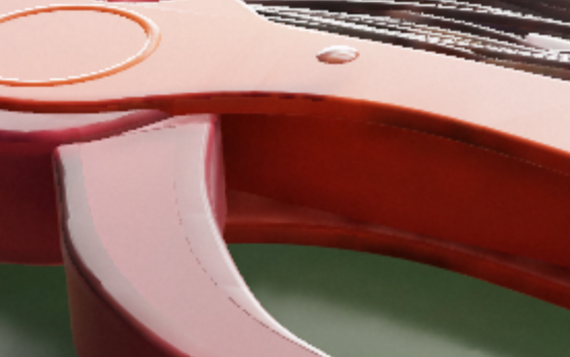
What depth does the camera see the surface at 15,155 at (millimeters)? About 448 mm.
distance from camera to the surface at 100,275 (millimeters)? About 416 mm.
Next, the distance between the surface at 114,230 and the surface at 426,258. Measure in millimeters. About 40 mm.
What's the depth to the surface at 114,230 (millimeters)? About 426 mm.
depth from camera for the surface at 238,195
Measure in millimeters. About 464 mm.
